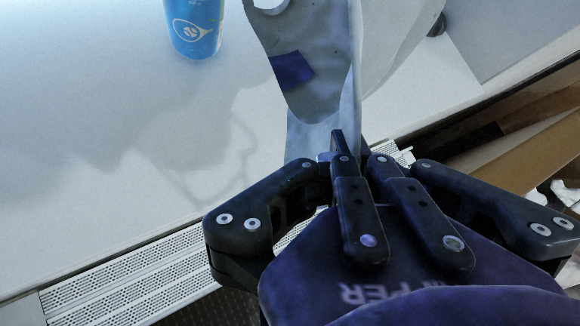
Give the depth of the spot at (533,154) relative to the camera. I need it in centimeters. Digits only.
67.9

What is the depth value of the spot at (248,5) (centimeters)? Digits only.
31.3

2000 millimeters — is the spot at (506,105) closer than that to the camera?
yes

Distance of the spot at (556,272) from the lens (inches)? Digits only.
3.7

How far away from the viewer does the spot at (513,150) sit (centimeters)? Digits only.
66.3

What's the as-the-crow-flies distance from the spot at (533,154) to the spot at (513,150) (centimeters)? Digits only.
6.5

